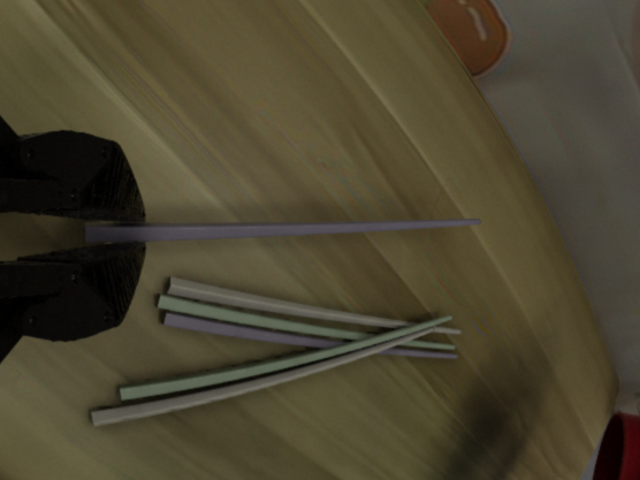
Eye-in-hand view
Pointing the fingers straight at the green chopstick located at x=131, y=393 calls for a shift of 18 mm left and 89 mm down.
The approach-axis offset between the TCP and the green chopstick located at x=131, y=393 is 24 mm.
